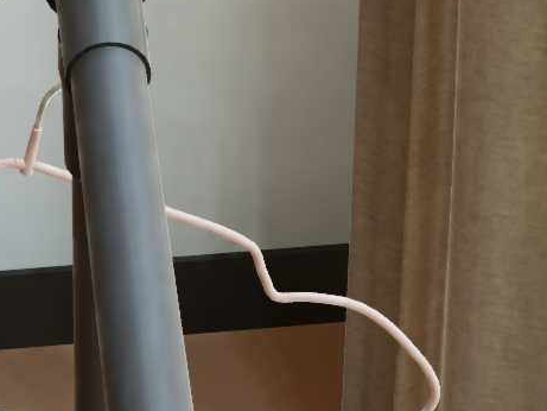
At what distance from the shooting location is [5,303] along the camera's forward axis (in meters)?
2.212

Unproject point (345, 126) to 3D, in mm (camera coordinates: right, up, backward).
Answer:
(56, 61, -2143)

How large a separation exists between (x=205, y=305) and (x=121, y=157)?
1519 mm

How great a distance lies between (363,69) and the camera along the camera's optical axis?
1.841 metres

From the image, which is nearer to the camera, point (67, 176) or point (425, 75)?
point (67, 176)

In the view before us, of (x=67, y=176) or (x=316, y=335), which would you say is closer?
(x=67, y=176)

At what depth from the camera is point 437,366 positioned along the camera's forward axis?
6.473ft

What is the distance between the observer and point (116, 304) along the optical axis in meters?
0.687

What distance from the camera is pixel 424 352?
6.433 feet

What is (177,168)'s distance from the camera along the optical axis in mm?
2148

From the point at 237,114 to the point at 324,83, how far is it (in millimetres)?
71

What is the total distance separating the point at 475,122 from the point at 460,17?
0.080 m

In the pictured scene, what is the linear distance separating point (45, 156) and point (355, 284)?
11.46 inches

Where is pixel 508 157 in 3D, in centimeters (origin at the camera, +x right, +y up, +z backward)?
(15.2, 3.1, -178.0)

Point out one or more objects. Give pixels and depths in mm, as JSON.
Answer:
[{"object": "clothes rack", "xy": [112, 265], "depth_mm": 698}]

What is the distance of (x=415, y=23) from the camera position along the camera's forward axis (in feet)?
5.715

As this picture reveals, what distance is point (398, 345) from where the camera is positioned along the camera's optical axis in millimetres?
1940

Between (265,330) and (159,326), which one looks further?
(265,330)
